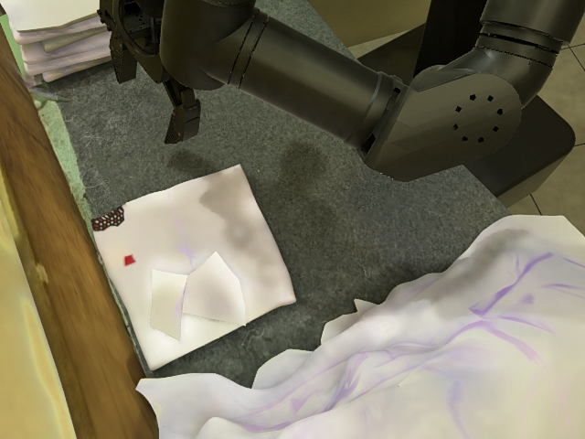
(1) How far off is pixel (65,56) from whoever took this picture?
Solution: 31.6 inches.
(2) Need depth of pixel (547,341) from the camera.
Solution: 19.3 inches.
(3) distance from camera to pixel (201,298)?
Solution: 24.7 inches.
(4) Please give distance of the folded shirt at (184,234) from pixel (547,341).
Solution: 19.1 inches.
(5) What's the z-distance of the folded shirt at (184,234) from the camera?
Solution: 26.7 inches.
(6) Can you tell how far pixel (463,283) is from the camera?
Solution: 22.0 inches.
